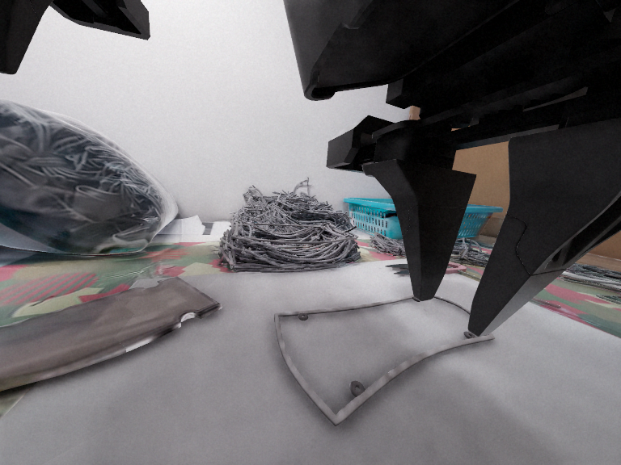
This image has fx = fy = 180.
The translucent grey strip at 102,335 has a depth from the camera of 78 millimetres.
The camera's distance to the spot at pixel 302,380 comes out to 70 millimetres.
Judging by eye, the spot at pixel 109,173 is 161 millimetres from the camera.
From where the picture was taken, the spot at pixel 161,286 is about 119 millimetres away.
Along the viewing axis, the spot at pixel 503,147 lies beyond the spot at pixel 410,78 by 351 millimetres.
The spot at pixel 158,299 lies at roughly 106 millimetres from the camera.
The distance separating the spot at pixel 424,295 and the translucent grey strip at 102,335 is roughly 151 millimetres.
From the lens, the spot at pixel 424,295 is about 96 millimetres away.
